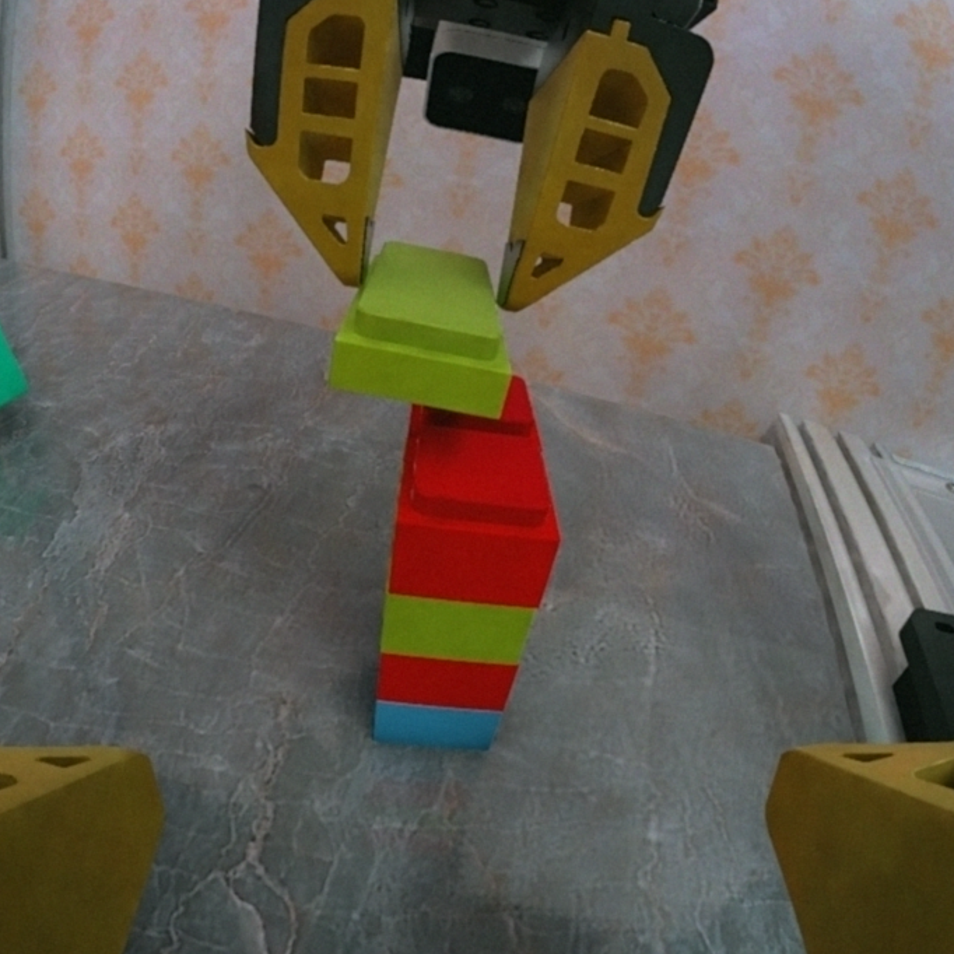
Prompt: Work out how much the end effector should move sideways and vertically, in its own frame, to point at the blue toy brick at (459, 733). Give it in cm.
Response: left by 0.1 centimeters / down by 4.0 centimeters

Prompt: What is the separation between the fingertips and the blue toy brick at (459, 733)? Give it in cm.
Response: 7.8 centimeters

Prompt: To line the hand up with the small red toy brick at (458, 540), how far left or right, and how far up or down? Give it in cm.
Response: left by 0.1 centimeters / up by 2.2 centimeters

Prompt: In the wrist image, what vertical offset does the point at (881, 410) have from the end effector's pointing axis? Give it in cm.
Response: up by 1.7 centimeters

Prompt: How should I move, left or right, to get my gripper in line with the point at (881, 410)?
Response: right

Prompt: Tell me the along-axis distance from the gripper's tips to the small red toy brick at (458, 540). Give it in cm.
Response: 4.3 centimeters

